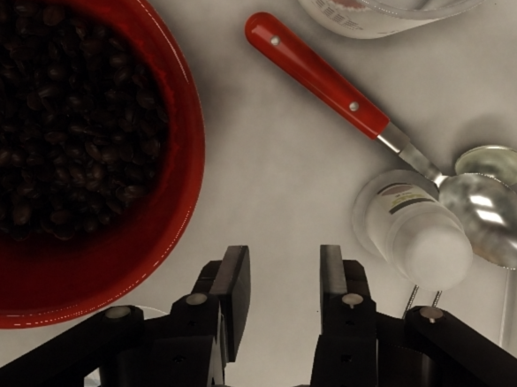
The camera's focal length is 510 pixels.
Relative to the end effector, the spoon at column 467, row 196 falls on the right.
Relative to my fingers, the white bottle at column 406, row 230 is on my right.
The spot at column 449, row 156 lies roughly 14 centimetres from the fingertips.
